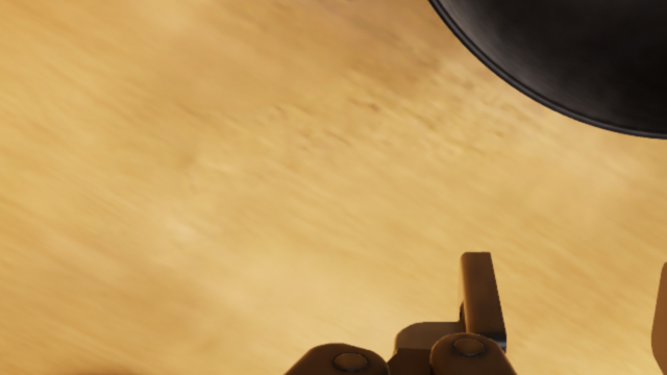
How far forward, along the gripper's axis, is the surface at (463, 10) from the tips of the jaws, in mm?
Measured along the approach axis, the fingertips are short of the surface at (463, 10) by 55mm.
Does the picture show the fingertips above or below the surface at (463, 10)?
In the picture, the fingertips are below the surface at (463, 10).
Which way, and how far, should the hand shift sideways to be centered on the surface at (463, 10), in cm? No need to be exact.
I need to move sideways to line up with the surface at (463, 10), and the move is 2cm to the left.
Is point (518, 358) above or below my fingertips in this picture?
In the picture, point (518, 358) is below the fingertips.
